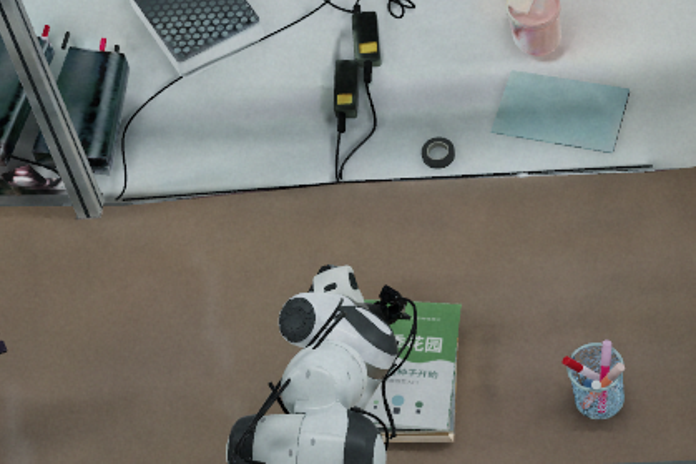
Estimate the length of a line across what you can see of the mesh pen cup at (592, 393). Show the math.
Actual size ≈ 8.5 cm
Edge pixels: (573, 393), (624, 393)
Apparent size = 624 − 573 = 51 px
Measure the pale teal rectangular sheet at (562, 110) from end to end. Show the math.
Actual size ≈ 21.9 cm
Edge pixels: (501, 100), (621, 121)
Apparent size = √((621 − 501)² + (121 − 100)²) = 122 px
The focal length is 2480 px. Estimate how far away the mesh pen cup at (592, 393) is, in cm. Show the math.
Distance from the camera = focal length × actual size ÷ apparent size = 2480 × 8.5 ÷ 51 = 413.3 cm
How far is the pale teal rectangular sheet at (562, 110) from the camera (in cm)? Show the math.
Distance from the camera = focal length × actual size ÷ apparent size = 2480 × 21.9 ÷ 122 = 445.2 cm
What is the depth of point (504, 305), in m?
4.240
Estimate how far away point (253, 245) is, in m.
4.418
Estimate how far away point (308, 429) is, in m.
3.370
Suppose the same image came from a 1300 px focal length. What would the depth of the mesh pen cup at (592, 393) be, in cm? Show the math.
Distance from the camera = focal length × actual size ÷ apparent size = 1300 × 8.5 ÷ 51 = 216.7 cm
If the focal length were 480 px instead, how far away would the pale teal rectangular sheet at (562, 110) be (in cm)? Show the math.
Distance from the camera = focal length × actual size ÷ apparent size = 480 × 21.9 ÷ 122 = 86.2 cm
